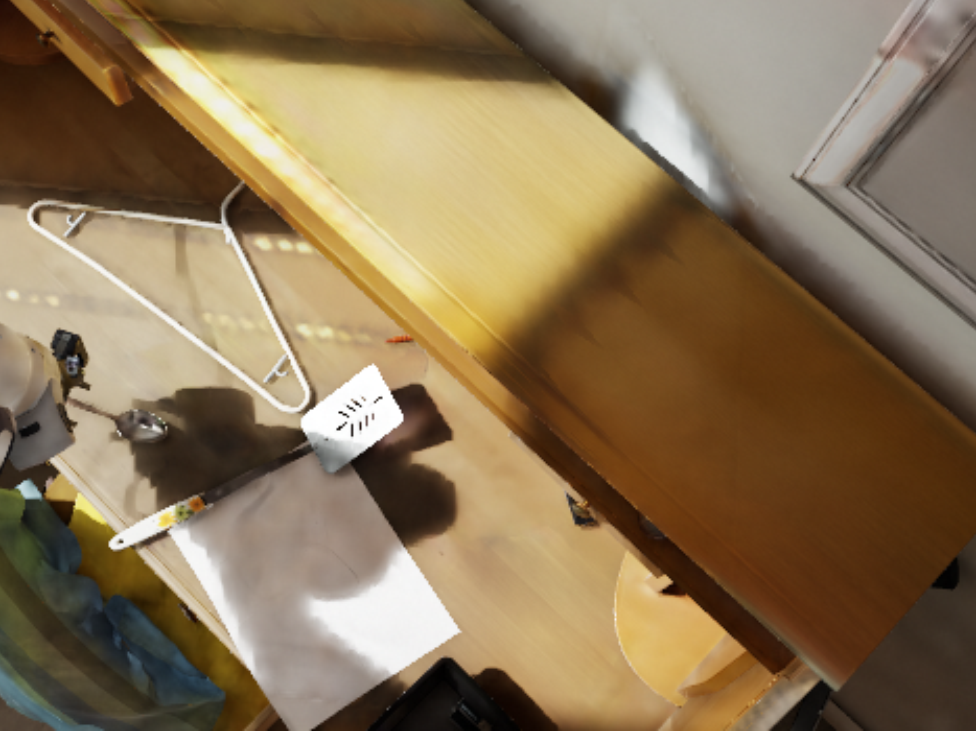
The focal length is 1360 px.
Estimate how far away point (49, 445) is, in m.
1.322
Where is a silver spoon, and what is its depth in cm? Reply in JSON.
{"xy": [126, 422], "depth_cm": 157.4}
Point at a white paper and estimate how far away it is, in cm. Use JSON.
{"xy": [324, 556], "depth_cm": 152.5}
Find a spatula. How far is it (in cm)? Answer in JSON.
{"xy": [339, 441], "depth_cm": 154.6}
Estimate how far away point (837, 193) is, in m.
1.041
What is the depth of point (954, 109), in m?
0.881
